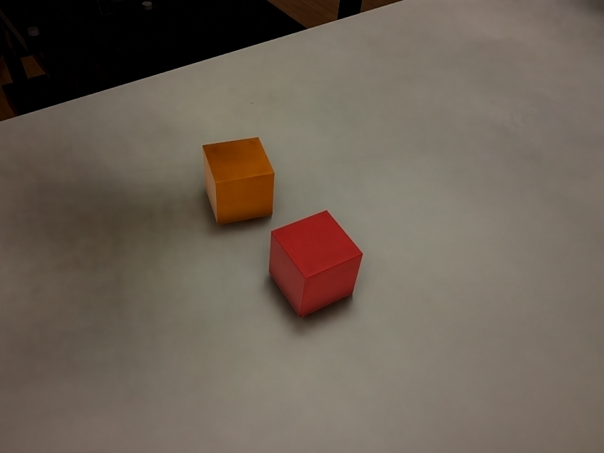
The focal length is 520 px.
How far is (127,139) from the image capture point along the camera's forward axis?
418 mm

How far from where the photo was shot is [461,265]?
0.357 m

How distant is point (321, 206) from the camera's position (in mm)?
384

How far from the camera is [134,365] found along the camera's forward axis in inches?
11.33

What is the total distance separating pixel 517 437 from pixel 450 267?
4.53 inches

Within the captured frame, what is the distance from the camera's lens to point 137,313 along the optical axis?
0.310 meters

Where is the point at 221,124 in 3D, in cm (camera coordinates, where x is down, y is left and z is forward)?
(-8.6, 6.8, 44.1)

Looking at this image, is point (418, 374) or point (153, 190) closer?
point (418, 374)

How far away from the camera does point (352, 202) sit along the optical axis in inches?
15.35

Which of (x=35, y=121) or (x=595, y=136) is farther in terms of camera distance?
(x=595, y=136)

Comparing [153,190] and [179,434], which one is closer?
[179,434]

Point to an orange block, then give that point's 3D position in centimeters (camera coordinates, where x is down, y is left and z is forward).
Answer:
(235, 177), at (-3.2, 4.3, 33.9)

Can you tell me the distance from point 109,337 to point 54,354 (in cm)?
3.0

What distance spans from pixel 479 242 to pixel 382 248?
0.072 meters

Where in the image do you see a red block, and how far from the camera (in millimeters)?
[318, 274], 292 millimeters

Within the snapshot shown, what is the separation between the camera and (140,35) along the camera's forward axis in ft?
1.632

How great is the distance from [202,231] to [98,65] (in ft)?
2.176

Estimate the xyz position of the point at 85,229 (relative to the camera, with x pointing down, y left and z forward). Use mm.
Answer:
(2, 146, 351)

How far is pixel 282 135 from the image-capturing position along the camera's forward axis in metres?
0.438
